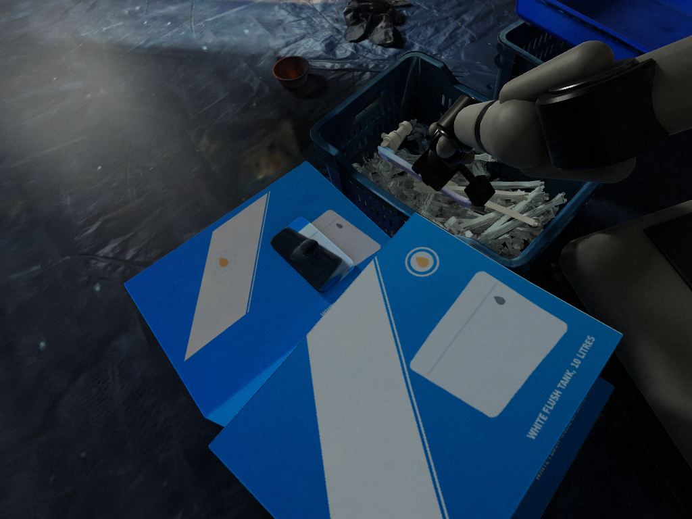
If I'm looking through this camera, how far away is the off-white plastic strip at (505, 211), in inches? Reply in plain English.
The distance between the camera and the off-white plastic strip at (505, 211) comes out to 35.7 inches.
Next, the distance between the reddish-brown bowl at (290, 75) and the black cloth at (380, 29). (Unit: inches) Reply in plain English.
Measured in 3D, the distance from the reddish-brown bowl at (290, 75) to the black cloth at (380, 29) is 13.1 inches.
depth from camera for the rounded rectangular slab at (312, 251)
(Unit: inches) Reply in plain English.
From the viewpoint of this photo, the rounded rectangular slab at (312, 251) is 34.3 inches away.
Find the depth of the black cloth at (380, 29). (Unit: inches) Reply in plain English.
The black cloth at (380, 29) has a depth from the camera of 57.0 inches.
